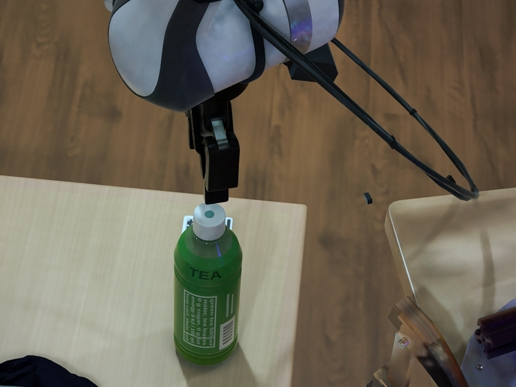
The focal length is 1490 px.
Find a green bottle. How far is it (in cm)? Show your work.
Pixel: (218, 264)
Endpoints: (173, 293), (240, 295)
Size in pixels = sqrt((240 - 173)^2 + (295 - 293)^2) = 67 px
Physical size: about 6.4 cm
Distance from the camera = focal length * physical size / size in pixels = 1490 * 6.4 / 67 = 142.3 cm
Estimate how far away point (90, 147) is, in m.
2.295
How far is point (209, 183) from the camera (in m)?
1.286
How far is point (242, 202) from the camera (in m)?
1.653
